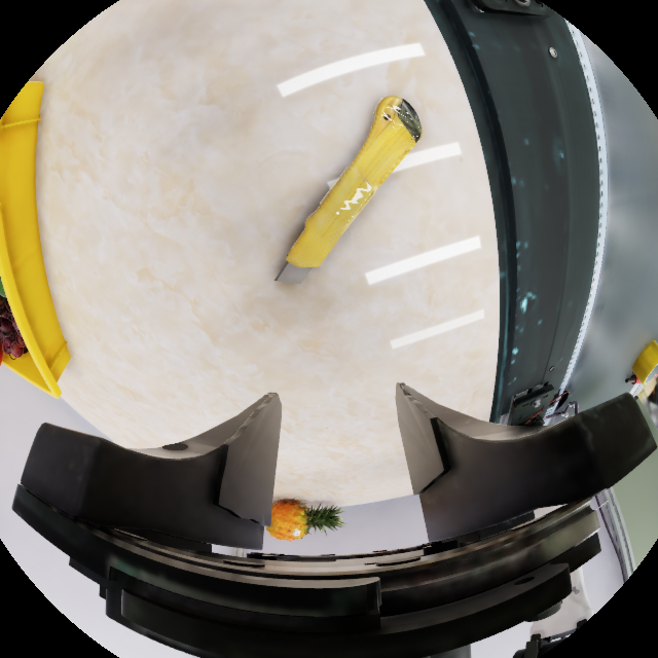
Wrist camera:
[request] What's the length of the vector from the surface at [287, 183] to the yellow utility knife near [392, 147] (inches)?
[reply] 2.7 inches
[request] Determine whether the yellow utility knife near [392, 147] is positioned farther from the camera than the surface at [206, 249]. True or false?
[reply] False
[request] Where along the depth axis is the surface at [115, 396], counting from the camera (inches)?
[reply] 11.9 inches
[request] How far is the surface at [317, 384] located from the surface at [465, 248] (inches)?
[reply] 7.5 inches
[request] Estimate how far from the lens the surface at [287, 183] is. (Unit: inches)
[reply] 6.1 inches
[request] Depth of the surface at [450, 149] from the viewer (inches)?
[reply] 5.4 inches
